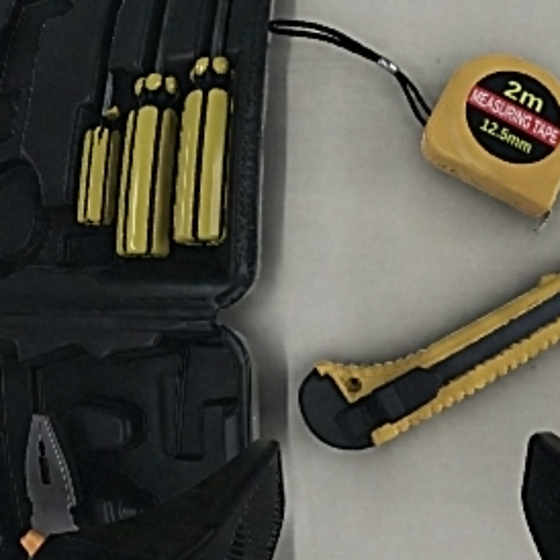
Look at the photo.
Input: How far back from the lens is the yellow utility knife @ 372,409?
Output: 18.1 cm
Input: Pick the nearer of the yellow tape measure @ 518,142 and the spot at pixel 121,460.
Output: the yellow tape measure @ 518,142
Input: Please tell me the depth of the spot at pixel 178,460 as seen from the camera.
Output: 19.5 cm
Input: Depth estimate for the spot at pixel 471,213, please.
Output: 18.6 cm
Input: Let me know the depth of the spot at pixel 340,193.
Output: 19.7 cm
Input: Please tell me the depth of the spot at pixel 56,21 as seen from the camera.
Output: 20.7 cm
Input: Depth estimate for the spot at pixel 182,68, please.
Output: 19.4 cm
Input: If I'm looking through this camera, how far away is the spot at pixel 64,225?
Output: 20.9 cm
